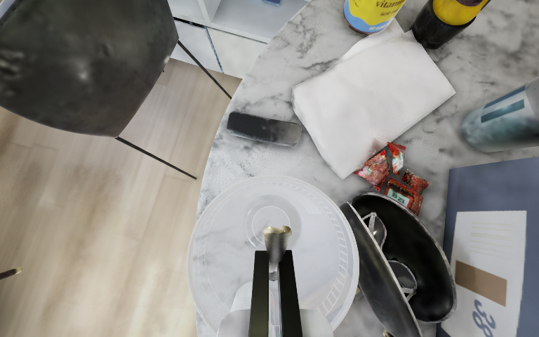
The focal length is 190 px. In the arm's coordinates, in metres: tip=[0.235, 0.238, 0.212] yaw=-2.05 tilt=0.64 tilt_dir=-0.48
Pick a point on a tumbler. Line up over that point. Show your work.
Tumbler: pixel (511, 116)
Where the gripper would land: (270, 220)
Offset right in the image ≈ 0.280 m
Offset up in the image ≈ 0.126 m
Image right, in the arm's axes = (cos(yaw), sin(yaw)) = (cos(-2.05), sin(-2.05)) = (-0.461, -0.887)
Image up, in the arm's axes = (-sin(yaw), cos(yaw)) = (0.887, -0.461)
Move = offset right × image right + offset up × image up = 0.280 × (-0.461, -0.887) + 0.126 × (0.887, -0.461) = (-0.017, -0.306) m
New position = tip + move = (0.235, 0.238) + (-0.017, -0.306) = (0.218, -0.068) m
Distance to move = √((-0.017)² + (-0.306)²) = 0.306 m
Lined up to begin with (within 0.02 m)? 0.306 ≥ 0.02, so no
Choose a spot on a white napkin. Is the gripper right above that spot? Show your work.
White napkin: pixel (342, 120)
Where the gripper would land: (270, 220)
Offset right in the image ≈ 0.106 m
Offset up in the image ≈ 0.144 m
Image right, in the arm's axes = (cos(yaw), sin(yaw)) = (cos(-2.05), sin(-2.05)) = (-0.461, -0.887)
Image up, in the arm's axes = (-sin(yaw), cos(yaw)) = (0.887, -0.461)
Move = offset right × image right + offset up × image up = 0.106 × (-0.461, -0.887) + 0.144 × (0.887, -0.461) = (0.079, -0.160) m
New position = tip + move = (0.235, 0.238) + (0.079, -0.160) = (0.314, 0.078) m
Distance to move = √(0.079² + (-0.160)²) = 0.178 m
Lined up (within 0.02 m)? 0.178 ≥ 0.02, so no
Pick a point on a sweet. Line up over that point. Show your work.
Sweet: pixel (420, 185)
Where the gripper would land: (270, 220)
Offset right in the image ≈ 0.207 m
Offset up in the image ≈ 0.048 m
Image right, in the arm's axes = (cos(yaw), sin(yaw)) = (cos(-2.05), sin(-2.05)) = (-0.461, -0.887)
Image up, in the arm's axes = (-sin(yaw), cos(yaw)) = (0.887, -0.461)
Move = offset right × image right + offset up × image up = 0.207 × (-0.461, -0.887) + 0.048 × (0.887, -0.461) = (-0.053, -0.206) m
New position = tip + move = (0.235, 0.238) + (-0.053, -0.206) = (0.182, 0.032) m
Distance to move = √((-0.053)² + (-0.206)²) = 0.213 m
Lined up to begin with (within 0.02 m)? 0.213 ≥ 0.02, so no
